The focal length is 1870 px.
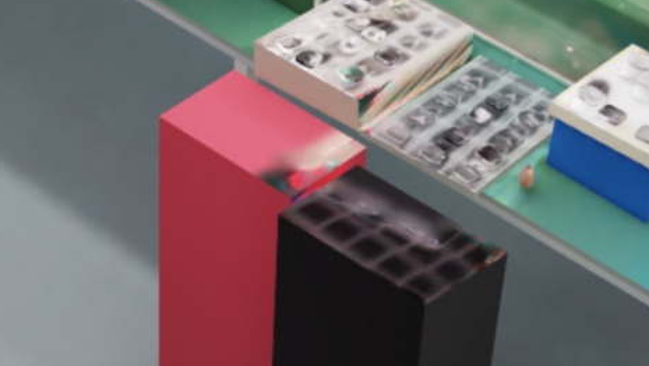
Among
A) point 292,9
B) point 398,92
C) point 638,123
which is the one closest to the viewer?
point 638,123

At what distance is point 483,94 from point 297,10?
0.420m

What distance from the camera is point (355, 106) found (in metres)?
3.283

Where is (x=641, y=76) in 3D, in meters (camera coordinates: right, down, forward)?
(0.550, -0.185, 3.231)

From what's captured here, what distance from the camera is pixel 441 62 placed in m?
3.431

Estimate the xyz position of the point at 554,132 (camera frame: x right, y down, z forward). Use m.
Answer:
(0.398, -0.088, 3.221)

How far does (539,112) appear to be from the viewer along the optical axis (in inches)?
132.48

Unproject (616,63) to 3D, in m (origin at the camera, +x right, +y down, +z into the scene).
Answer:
(0.512, -0.209, 3.267)

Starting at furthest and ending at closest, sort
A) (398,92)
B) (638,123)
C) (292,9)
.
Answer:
(292,9) → (398,92) → (638,123)

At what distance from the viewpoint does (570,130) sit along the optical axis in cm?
319.3

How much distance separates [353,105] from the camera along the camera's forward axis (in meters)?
3.283

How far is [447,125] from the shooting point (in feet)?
10.890

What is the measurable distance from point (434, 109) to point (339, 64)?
0.619 ft

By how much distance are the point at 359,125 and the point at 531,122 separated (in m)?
0.310

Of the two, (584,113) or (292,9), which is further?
(292,9)

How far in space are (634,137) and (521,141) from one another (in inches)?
9.81

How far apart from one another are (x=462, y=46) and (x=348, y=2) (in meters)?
0.231

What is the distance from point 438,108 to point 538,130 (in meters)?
0.183

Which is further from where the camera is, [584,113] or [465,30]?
[465,30]

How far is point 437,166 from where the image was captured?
10.579 ft

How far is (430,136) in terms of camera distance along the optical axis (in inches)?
129.57

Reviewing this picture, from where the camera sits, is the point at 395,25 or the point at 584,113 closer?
the point at 584,113

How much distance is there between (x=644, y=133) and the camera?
310.8cm
